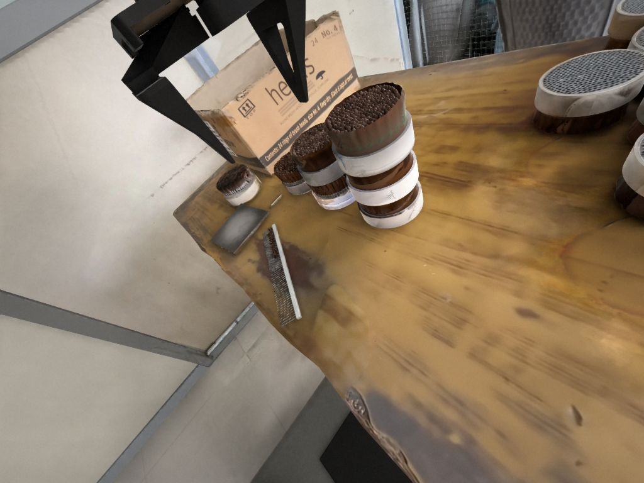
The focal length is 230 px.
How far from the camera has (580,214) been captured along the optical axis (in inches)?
8.79

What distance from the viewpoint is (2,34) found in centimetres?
52.8

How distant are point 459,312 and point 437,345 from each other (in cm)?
3.7

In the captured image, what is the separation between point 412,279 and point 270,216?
285 mm

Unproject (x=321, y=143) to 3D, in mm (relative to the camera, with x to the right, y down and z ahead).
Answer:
(-1, -130, 313)

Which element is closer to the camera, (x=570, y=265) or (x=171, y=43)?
(x=171, y=43)

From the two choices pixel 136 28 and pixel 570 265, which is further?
pixel 570 265

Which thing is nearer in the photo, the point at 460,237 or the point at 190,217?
the point at 460,237

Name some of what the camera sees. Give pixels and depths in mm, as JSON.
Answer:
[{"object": "silver metal comb", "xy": [274, 255], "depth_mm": 364}, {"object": "grey plate", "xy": [231, 243], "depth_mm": 436}]

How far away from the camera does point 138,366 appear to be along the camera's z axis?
3.291 ft

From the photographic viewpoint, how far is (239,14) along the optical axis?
0.483 feet

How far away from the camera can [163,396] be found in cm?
113.2

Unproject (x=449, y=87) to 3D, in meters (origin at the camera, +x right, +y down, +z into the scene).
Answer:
(0.238, -0.287, 0.438)

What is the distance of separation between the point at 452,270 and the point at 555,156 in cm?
18.4

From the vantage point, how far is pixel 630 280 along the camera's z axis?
182 millimetres

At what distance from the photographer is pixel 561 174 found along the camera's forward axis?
0.831ft

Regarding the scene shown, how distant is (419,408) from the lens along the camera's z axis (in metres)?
0.192

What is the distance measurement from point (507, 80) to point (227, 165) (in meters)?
0.660
